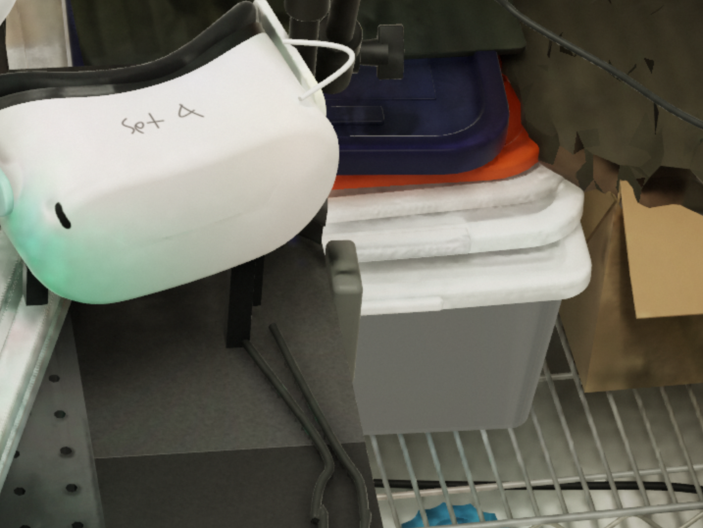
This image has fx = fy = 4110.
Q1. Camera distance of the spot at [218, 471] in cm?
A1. Roughly 204cm.

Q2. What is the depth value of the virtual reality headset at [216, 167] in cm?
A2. Looks like 197cm.

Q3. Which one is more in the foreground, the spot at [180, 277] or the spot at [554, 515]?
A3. Going with the spot at [180, 277].

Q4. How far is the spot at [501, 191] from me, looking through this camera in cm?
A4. That's 286cm.

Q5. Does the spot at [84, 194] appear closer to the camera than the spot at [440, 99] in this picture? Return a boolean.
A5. true

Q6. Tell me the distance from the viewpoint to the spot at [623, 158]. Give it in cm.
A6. I'd say 285cm.

